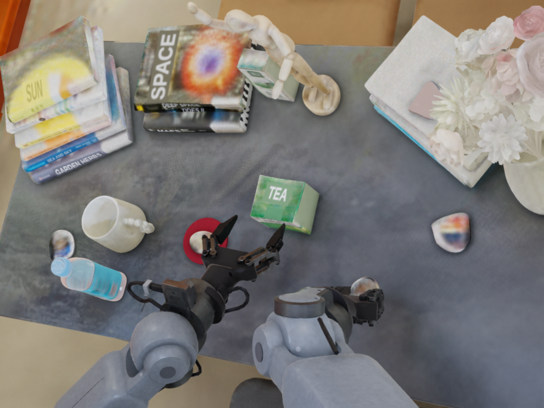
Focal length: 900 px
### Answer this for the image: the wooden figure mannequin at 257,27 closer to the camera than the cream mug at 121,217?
yes

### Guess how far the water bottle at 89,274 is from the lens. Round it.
Looking through the camera, the water bottle at 89,274 is about 1.5 meters away.

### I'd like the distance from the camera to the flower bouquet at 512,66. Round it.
The flower bouquet at 512,66 sits 1.1 meters from the camera.

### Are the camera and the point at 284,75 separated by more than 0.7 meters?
yes

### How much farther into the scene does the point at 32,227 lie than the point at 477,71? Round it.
The depth gap between the point at 477,71 and the farther point at 32,227 is 0.6 meters.

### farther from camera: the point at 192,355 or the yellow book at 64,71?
Comparing the point at 192,355 with the yellow book at 64,71, the object at greater depth is the yellow book at 64,71.

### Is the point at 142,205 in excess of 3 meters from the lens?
no

